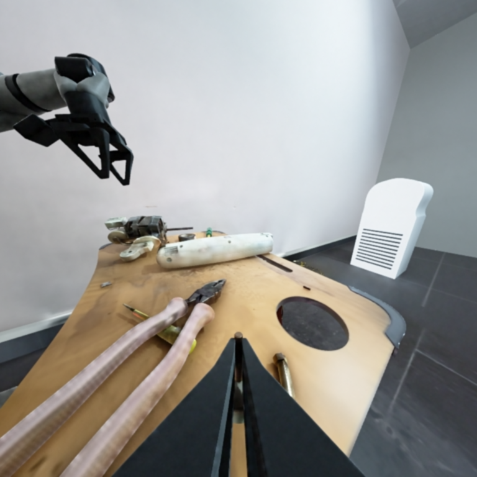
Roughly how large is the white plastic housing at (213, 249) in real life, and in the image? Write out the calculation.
Actual span: about 27.0 cm
Endpoints: (155, 257), (273, 241)
Span in pixels = sqrt((273 - 155)^2 + (257 - 241)^2) = 119 px
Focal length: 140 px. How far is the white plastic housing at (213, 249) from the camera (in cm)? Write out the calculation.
Distance = focal length * actual span / span in pixels = 140 * 27.0 / 119 = 31.8 cm
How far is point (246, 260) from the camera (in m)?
0.341
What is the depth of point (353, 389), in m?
0.111
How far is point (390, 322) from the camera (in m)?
0.172
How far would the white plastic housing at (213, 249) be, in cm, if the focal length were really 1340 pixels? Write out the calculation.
Distance = focal length * actual span / span in pixels = 1340 * 27.0 / 119 = 304.0 cm
